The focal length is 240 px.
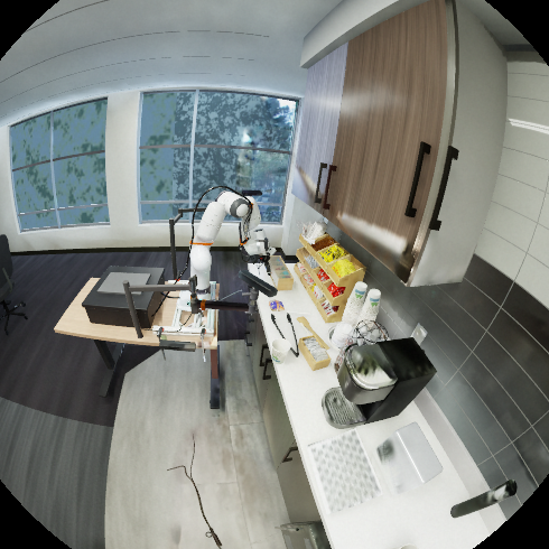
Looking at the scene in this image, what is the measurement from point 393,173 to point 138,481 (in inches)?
84.79

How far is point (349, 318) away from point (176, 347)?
2.993ft

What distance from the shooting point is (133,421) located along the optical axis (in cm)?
134.0

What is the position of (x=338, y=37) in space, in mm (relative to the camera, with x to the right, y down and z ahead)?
(328, -1182, 724)

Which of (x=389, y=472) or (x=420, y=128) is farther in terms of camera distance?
(x=389, y=472)

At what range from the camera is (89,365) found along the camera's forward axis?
1.636m

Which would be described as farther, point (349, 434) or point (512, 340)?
point (349, 434)

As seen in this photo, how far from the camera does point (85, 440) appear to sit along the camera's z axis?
3.436ft

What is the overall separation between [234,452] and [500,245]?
6.154ft

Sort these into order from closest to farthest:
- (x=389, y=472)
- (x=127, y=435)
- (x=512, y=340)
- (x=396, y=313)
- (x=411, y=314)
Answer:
(x=512, y=340)
(x=389, y=472)
(x=411, y=314)
(x=396, y=313)
(x=127, y=435)

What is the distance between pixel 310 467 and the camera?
643mm

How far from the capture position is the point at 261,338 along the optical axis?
1545 mm

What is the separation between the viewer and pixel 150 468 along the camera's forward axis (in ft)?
3.488

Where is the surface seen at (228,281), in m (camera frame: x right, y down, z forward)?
(-0.647, 0.102, 3.252)

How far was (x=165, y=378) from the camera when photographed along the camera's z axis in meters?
1.771

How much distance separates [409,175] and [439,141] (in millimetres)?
150

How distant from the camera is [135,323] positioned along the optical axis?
1.061 m
